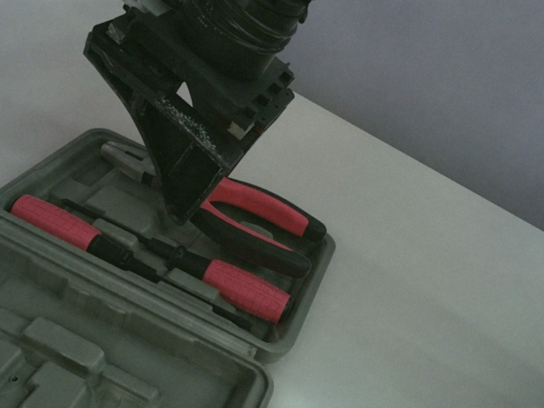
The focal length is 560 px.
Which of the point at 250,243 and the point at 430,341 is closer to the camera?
the point at 250,243

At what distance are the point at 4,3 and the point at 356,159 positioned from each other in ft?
1.305

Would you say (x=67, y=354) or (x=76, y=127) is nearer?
(x=67, y=354)

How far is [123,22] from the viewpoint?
0.282m

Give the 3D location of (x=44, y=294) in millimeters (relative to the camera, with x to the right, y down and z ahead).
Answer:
(-127, 51, 312)

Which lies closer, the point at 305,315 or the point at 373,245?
the point at 305,315

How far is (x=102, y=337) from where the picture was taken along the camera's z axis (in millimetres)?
300

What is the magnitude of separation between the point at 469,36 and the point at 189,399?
1.480ft

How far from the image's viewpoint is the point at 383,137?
652mm

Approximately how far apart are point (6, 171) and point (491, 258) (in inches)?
15.36

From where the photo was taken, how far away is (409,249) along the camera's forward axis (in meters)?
0.456

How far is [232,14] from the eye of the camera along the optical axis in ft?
0.897

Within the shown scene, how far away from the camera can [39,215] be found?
331 millimetres

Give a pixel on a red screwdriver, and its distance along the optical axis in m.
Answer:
(243, 296), 0.334 m

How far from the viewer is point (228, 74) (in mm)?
296

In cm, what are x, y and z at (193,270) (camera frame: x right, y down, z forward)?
(-4.8, 4.1, 34.2)

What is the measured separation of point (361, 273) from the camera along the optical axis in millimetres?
416

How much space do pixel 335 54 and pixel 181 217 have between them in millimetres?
363
